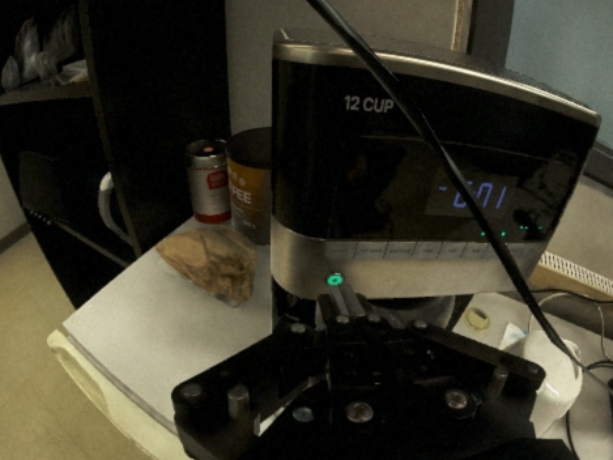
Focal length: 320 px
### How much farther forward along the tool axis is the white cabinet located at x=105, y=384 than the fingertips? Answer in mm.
Approximately 138 mm

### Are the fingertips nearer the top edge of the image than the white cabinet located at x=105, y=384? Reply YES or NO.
YES

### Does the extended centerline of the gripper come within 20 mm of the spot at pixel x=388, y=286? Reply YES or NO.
NO

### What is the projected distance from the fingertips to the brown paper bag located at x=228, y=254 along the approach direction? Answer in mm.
Approximately 287 mm

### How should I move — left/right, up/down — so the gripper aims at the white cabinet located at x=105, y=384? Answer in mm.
Left: 259 mm / down: 202 mm

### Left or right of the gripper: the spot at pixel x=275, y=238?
Left

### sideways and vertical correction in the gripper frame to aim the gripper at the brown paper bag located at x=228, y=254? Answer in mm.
Left: 105 mm / down: 66 mm

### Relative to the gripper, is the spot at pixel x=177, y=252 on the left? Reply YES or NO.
YES

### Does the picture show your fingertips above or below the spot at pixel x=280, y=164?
Below

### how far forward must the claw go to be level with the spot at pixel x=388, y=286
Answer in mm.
Approximately 13 mm

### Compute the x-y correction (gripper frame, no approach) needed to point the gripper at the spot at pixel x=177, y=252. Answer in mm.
Left: 188 mm / down: 70 mm

